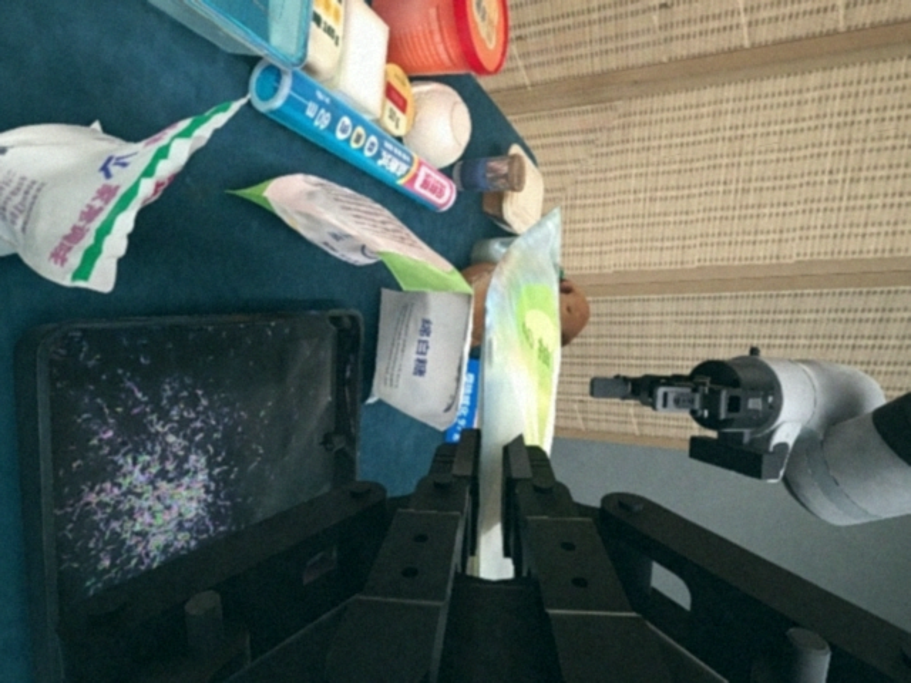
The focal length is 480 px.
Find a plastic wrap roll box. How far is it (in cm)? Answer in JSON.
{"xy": [312, 108], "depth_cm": 39.9}
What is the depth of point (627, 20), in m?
1.005
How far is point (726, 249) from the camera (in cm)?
106.1
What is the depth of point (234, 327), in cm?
39.5
